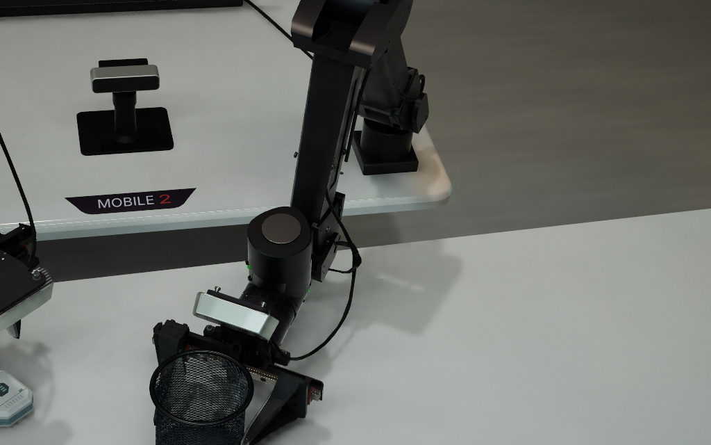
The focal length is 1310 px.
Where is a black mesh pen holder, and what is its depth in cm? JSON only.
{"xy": [210, 425], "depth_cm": 112.8}
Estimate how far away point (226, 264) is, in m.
1.432
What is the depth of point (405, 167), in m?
1.571
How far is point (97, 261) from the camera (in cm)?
168.2
